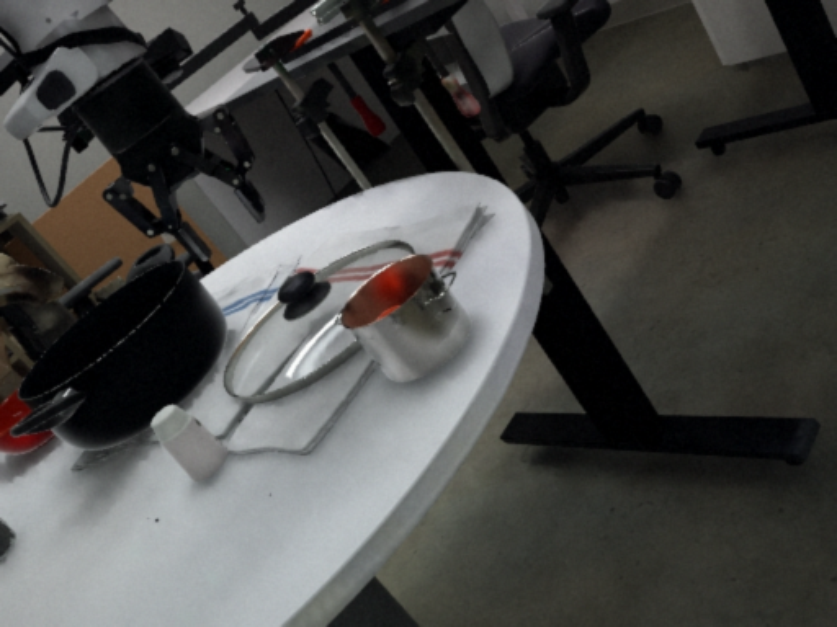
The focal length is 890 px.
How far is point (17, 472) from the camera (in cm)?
116.0
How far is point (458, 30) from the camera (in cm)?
207.5
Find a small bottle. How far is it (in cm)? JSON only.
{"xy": [195, 446], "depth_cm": 80.7}
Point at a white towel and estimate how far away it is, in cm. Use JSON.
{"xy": [286, 417], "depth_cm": 81.0}
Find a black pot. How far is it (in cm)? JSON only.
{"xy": [147, 325], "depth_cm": 95.2}
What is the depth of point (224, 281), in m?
1.308
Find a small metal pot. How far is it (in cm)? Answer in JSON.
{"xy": [425, 314], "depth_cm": 71.3}
